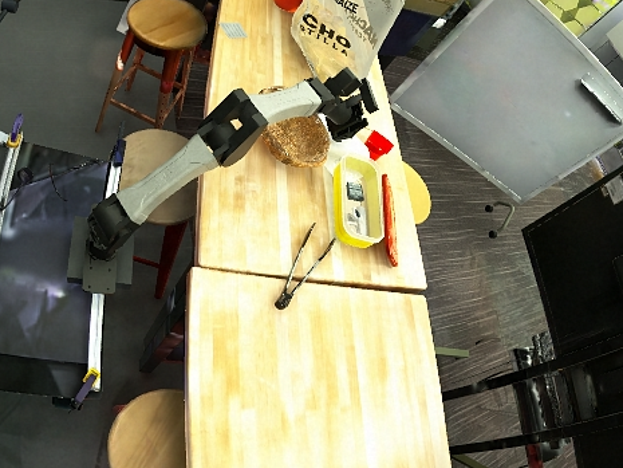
### Pixel (x=614, y=191) closer than 120 in to the lens? Return JSON.
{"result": true}

### Please tell me the depth of the yellow plastic container at (x=359, y=168) as seen from the camera. Use inches. Return JSON.
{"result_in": 45.2}

### Depth to the brown wicker basket at (x=296, y=141), please. Use inches. Return JSON.
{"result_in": 42.4}

### In this image, is pixel (x=161, y=234) over 30 in away from the camera? Return JSON.
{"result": true}

### Check whether pixel (x=391, y=335) lies at a greater depth than pixel (x=350, y=412). Return JSON.
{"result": true}

### Between pixel (x=18, y=439) and pixel (x=249, y=169), which is further from where the shot was taken? Return JSON.
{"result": "pixel (x=18, y=439)"}

